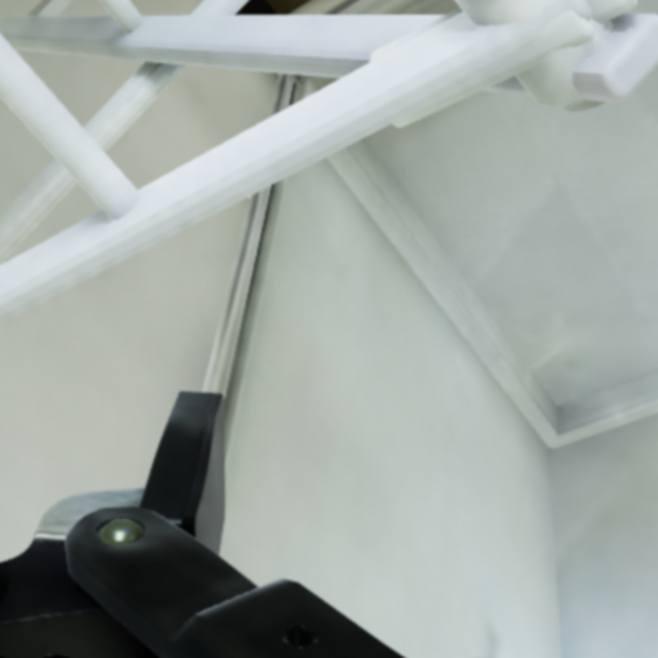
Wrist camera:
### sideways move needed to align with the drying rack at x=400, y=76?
Left: 1.2 cm

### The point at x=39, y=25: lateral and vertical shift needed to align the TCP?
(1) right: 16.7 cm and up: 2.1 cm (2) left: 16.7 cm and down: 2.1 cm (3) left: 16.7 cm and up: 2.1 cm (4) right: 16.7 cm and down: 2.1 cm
3

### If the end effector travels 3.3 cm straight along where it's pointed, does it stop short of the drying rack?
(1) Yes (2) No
1

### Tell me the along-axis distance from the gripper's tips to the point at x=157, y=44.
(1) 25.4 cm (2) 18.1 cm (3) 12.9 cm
1

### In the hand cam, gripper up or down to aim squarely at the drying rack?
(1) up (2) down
1

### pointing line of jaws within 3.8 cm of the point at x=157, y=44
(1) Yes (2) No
2

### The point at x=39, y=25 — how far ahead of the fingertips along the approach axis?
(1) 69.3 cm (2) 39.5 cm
2

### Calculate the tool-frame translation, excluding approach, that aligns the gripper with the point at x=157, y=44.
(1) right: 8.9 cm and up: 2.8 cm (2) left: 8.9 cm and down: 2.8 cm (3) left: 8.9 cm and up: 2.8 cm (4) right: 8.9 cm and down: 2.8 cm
3

